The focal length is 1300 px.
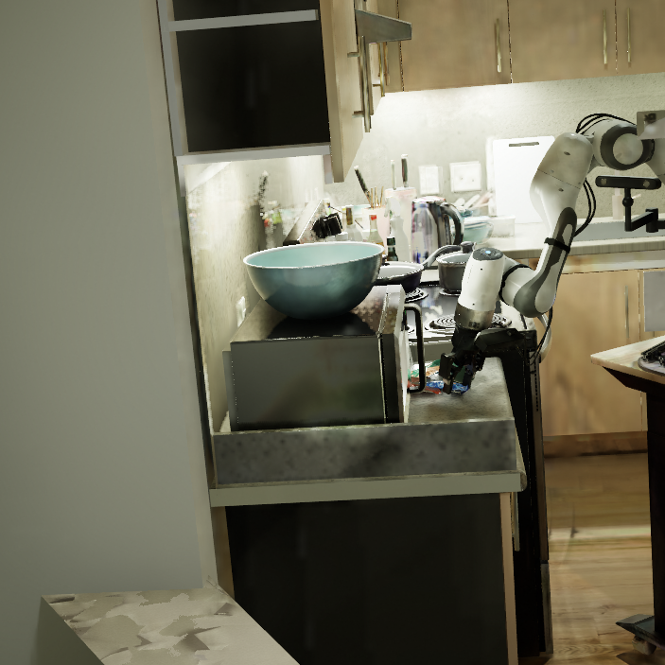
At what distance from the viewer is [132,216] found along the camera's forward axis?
2.302 metres

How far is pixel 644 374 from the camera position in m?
3.178

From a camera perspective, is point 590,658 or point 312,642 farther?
point 590,658

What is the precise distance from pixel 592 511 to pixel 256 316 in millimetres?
2213

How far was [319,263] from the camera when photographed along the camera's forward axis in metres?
2.842

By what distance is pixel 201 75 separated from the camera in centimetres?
242.8

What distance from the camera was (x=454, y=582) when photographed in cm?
264.5

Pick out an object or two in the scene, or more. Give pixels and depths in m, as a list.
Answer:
- oven door [539,500]: 3.448 m
- blue bowl [322,293]: 2.594 m

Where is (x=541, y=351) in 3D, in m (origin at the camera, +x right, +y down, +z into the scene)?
(0.547, 0.050, 3.390)

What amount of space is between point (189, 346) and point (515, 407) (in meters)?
1.204

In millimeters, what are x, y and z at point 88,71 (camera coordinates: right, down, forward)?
(-422, -451, 2249)

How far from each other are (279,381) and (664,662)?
1579 millimetres

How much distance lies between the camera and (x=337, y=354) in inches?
99.61

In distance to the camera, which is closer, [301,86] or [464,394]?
[301,86]

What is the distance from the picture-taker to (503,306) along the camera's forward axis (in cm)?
368.6

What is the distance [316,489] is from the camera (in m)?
2.541

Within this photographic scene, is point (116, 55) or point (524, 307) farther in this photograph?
point (524, 307)

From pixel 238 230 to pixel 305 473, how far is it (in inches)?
29.04
